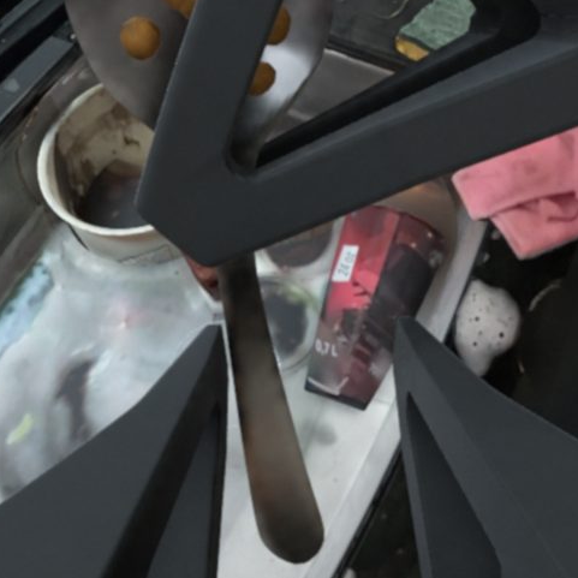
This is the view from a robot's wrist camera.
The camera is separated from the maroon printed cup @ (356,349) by 394 millimeters.
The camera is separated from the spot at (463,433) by 69 millimeters.
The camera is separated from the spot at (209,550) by 91 millimeters.
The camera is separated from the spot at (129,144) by 507 millimeters.
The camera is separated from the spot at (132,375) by 404 millimeters.
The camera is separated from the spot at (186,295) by 429 millimeters.
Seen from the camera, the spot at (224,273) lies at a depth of 85 millimeters.
